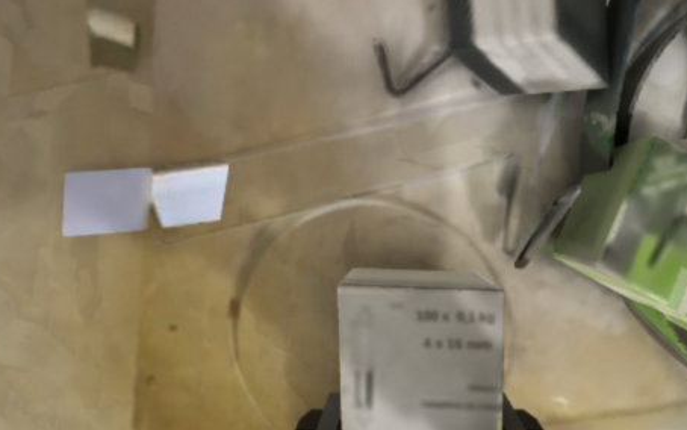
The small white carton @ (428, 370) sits four inches from the camera.
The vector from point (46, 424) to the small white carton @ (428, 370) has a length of six inches.
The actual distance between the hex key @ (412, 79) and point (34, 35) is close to five inches.
